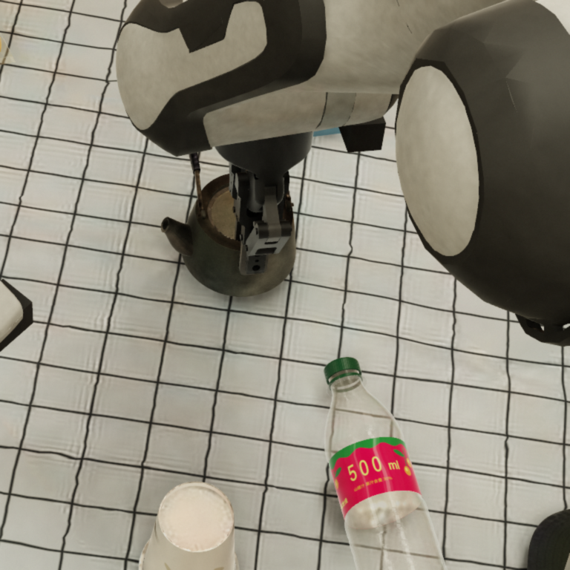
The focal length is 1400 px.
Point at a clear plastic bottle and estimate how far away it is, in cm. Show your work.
Pixel: (375, 492)
Edge pixels: (335, 489), (411, 464)
Size in the image = sqrt((411 - 335)^2 + (489 - 464)^2) = 80 px
True size ≈ 6.0 cm
Depth = focal length * true size / size in the image = 1400 * 6.0 / 80 = 105.0 cm
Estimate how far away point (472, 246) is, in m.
0.471
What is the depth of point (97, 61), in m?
1.297
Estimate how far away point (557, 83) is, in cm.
44.9
